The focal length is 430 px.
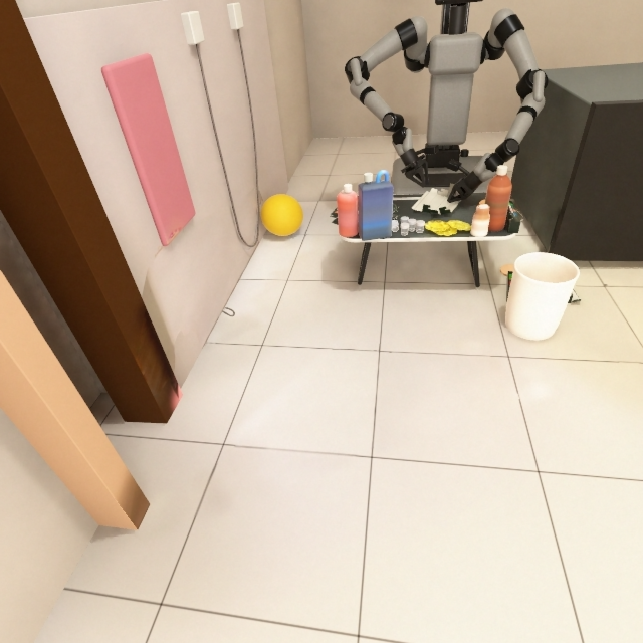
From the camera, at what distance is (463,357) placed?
53.32 inches

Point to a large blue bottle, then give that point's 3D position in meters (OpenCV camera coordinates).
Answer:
(381,222), at (0.199, -0.330, 1.432)

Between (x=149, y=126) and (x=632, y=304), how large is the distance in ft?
5.333

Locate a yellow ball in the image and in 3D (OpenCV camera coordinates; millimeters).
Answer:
(275, 220), at (-209, -462, 1965)

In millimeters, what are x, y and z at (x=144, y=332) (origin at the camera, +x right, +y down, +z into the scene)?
(-457, 27, 1107)

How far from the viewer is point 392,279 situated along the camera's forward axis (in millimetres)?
1724

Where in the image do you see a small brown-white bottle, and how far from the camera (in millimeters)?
[481, 214], 1384 millimeters

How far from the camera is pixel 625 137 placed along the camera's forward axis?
1.371 meters

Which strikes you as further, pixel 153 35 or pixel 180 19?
pixel 180 19

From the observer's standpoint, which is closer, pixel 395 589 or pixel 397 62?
pixel 395 589

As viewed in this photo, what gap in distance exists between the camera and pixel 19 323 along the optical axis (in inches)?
26.14

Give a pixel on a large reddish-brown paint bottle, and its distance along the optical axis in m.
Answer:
(499,190), 1.359 m

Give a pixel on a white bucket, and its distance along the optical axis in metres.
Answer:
(534, 277), 1.423 metres

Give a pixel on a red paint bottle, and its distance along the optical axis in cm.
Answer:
(351, 225), 146.9 cm

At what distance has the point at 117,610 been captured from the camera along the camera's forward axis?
2.862 feet

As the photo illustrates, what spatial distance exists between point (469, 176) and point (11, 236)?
1.410 m

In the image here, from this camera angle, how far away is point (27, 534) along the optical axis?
81.5 centimetres

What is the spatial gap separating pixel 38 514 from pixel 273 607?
0.496 metres

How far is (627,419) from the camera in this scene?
1.128 meters

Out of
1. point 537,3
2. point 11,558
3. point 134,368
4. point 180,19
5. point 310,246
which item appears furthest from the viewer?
point 537,3

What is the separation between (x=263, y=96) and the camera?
2.045m

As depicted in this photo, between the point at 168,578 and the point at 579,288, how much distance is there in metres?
1.585

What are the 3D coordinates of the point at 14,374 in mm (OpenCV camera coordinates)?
(-485, 83, 679)
